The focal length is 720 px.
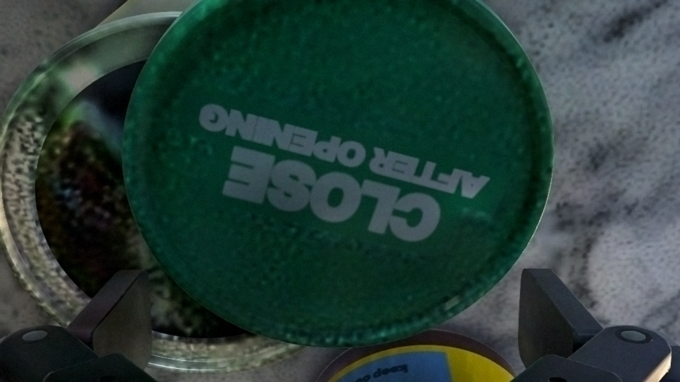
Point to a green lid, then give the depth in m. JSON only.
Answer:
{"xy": [344, 114], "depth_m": 0.139}

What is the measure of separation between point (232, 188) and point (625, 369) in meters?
0.079

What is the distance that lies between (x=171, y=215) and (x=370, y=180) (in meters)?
0.042

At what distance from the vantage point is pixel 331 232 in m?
0.151

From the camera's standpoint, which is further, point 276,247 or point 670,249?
point 670,249

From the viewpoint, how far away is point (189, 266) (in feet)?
0.507

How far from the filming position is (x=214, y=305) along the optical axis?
158 millimetres

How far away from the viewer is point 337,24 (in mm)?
131

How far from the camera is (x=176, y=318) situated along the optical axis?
6.92 inches

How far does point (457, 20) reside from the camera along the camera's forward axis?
0.131 meters

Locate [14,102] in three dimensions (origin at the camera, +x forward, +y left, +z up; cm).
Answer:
(14.3, 6.4, 1.8)

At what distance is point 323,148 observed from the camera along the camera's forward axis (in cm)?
14.2

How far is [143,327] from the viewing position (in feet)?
0.528

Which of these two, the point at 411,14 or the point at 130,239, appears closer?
the point at 411,14

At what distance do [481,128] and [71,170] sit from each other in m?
0.089

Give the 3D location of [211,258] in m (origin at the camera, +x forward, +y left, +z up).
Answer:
(0.154, 0.027, -0.014)

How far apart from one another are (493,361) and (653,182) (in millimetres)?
76

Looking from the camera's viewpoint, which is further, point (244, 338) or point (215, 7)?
point (244, 338)
